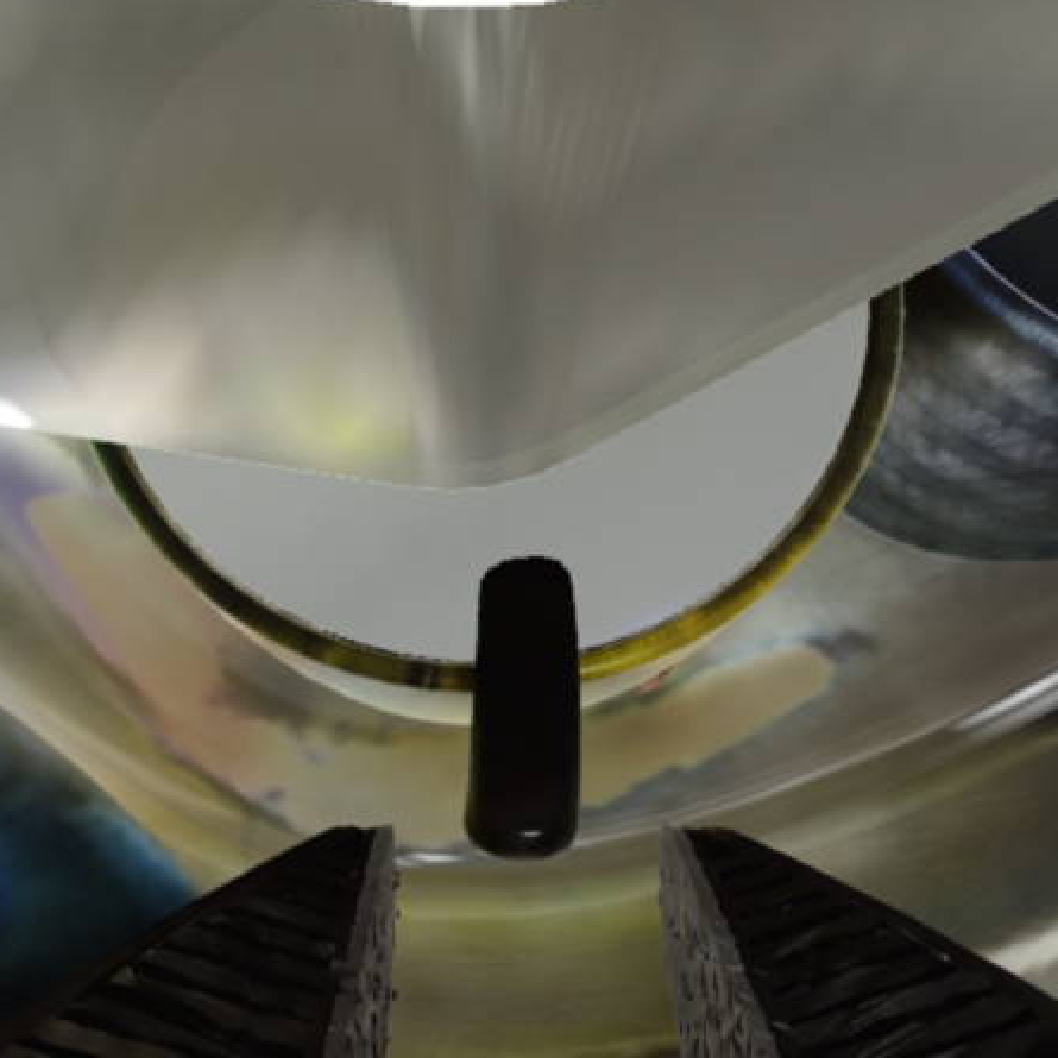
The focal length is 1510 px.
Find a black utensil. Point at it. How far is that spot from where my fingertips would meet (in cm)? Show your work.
Where the fingertips would meet: pixel (527, 862), depth ≈ 13.2 cm
Black utensil: pixel (545, 804), depth ≈ 13.7 cm
Forward = object depth - fingertip depth = 13.7 - 13.2 = 0.5 cm
Right of the fingertips ≈ 0.2 cm
Down from the fingertips ≈ -0.4 cm
Total distance = √(forward² + right² + down²) = √(0.5² + 0.2² + (-0.4)²) = 0.7 cm
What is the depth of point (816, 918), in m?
0.110
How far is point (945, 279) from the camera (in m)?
0.185
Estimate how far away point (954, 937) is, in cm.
15.7
